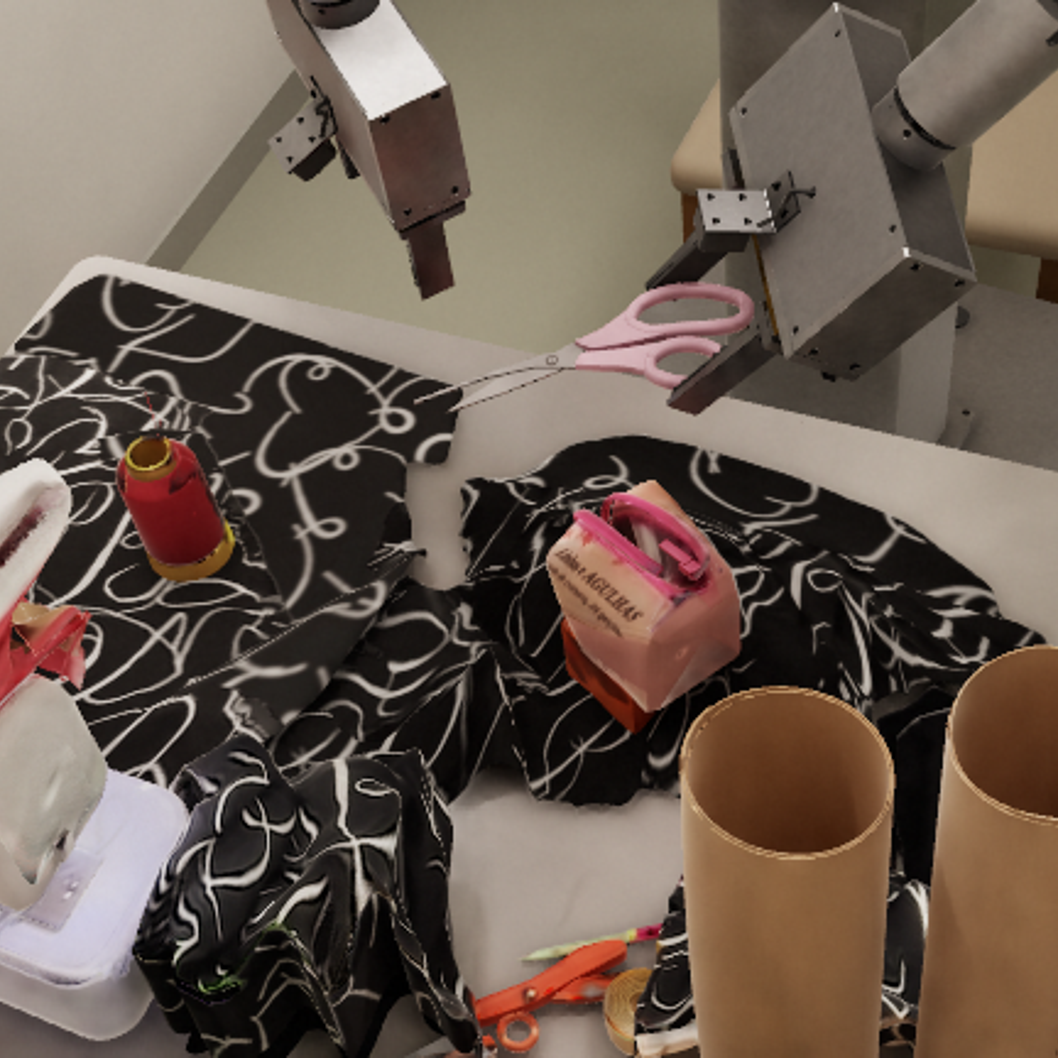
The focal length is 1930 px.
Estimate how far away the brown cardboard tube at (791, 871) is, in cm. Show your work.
Physical span ≈ 7.4 cm
Edge pixels: (683, 871), (889, 871)
Span in the image = 889 − 683 = 206 px
Depth = focal length × physical span ÷ span in the image = 1930 × 7.4 ÷ 206 = 69.3 cm
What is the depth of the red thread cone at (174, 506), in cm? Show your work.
Physical span ≈ 5.5 cm
Edge pixels: (135, 525), (210, 489)
Span in the image = √((210 − 135)² + (525 − 489)²) = 83 px
Depth = focal length × physical span ÷ span in the image = 1930 × 5.5 ÷ 83 = 127.9 cm
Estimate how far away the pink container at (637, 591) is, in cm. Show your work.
Physical span ≈ 11.6 cm
Edge pixels: (587, 509), (703, 678)
Span in the image = √((703 − 587)² + (678 − 509)²) = 205 px
Depth = focal length × physical span ÷ span in the image = 1930 × 11.6 ÷ 205 = 109.2 cm
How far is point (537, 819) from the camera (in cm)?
112.8
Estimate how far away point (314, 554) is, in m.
1.28
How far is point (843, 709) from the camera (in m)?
0.70
